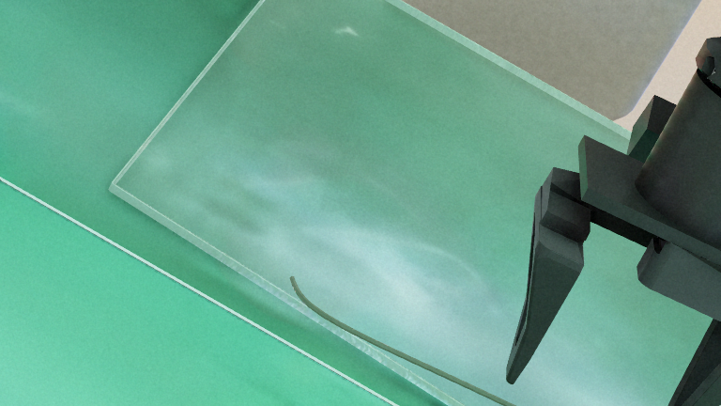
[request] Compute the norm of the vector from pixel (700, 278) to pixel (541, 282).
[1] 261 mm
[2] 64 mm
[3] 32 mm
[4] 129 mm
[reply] 2
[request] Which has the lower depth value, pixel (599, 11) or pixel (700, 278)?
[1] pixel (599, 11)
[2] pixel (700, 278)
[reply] 2
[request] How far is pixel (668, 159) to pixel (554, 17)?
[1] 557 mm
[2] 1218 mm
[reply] 1
